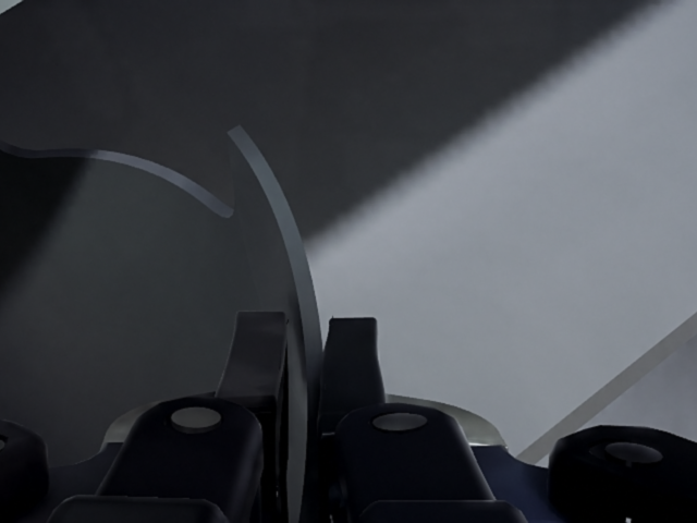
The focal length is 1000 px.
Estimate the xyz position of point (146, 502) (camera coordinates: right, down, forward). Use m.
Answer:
(-0.014, 0.016, 0.067)

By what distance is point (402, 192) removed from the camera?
1.385 feet

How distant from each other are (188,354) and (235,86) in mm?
275

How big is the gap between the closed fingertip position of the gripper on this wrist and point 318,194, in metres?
0.296

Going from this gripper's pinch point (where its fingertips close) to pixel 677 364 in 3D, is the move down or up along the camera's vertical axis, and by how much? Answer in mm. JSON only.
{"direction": "down", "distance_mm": 53}

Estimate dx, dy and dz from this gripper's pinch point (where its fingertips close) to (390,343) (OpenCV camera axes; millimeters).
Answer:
(21, 16, 243)

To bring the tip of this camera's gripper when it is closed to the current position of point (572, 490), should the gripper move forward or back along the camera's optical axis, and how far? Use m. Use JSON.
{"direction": "back", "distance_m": 0.055}

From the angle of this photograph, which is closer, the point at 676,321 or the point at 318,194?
the point at 676,321

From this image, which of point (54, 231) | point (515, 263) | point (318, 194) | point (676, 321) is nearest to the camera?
point (54, 231)

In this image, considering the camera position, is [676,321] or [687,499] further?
[676,321]

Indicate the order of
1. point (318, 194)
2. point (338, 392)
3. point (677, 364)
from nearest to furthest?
point (338, 392) → point (318, 194) → point (677, 364)

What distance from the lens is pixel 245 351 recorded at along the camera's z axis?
0.115 m

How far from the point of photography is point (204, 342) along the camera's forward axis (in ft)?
0.711

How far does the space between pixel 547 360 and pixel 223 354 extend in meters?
0.180

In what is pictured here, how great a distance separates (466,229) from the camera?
1.327 feet

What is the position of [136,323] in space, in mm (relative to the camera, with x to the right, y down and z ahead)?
(-48, 14, 224)

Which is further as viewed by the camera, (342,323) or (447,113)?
(447,113)

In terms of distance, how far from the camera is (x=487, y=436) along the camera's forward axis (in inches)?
4.00

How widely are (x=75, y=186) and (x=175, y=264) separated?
0.99 inches

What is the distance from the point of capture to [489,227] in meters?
0.403

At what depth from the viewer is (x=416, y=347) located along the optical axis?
1.238 ft

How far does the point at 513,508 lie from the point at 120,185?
5.38 inches

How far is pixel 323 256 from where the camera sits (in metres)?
0.410

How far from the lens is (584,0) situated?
1.534ft

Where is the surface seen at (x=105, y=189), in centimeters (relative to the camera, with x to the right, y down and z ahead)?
(-4.7, -1.4, 19.3)

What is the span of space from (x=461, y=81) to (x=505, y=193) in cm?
6.9

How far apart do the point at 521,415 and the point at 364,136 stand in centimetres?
15.3
